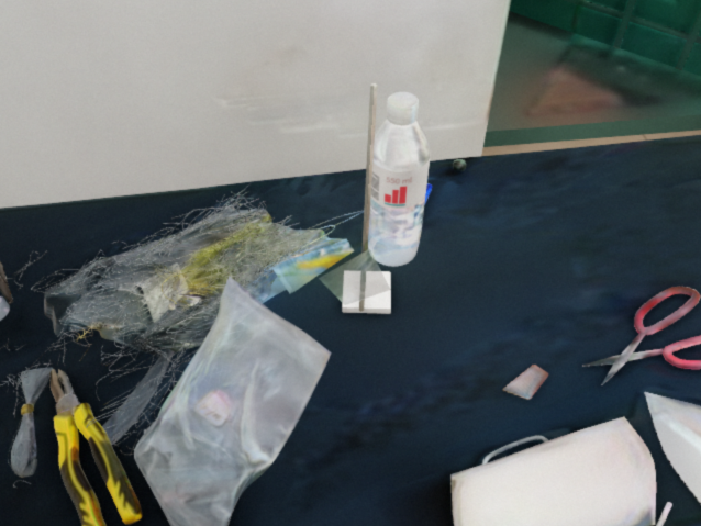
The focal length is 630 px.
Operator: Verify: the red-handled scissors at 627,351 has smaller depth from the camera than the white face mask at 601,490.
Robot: no
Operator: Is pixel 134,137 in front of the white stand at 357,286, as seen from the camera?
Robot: no
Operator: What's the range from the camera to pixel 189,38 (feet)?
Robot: ~5.2 feet
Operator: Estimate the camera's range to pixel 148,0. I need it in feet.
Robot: ~4.9 feet
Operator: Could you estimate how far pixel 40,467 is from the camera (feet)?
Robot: ~2.0 feet
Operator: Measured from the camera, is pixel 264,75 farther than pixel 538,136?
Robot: no
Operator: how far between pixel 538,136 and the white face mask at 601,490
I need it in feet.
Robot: ~5.6 feet
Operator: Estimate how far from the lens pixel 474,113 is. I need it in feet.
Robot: ~6.1 feet
